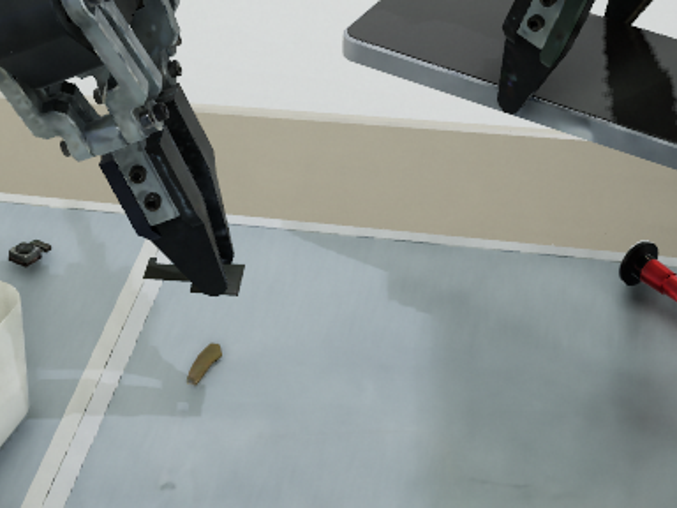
Measured in 3D, the distance from the surface at (501, 364) to the red precision screwdriver at (646, 260) is 3.0 inches.
distance from the surface at (513, 367) to the surface at (342, 231) is roughly 4.2 inches
The distance of the brown scrap at (201, 364) from the surface at (25, 327) is about 2.7 inches.
A straight line from the surface at (348, 336) to the surface at (626, 82) would be 5.3 inches long.
The depth at the surface at (6, 366) is 23.7 inches.
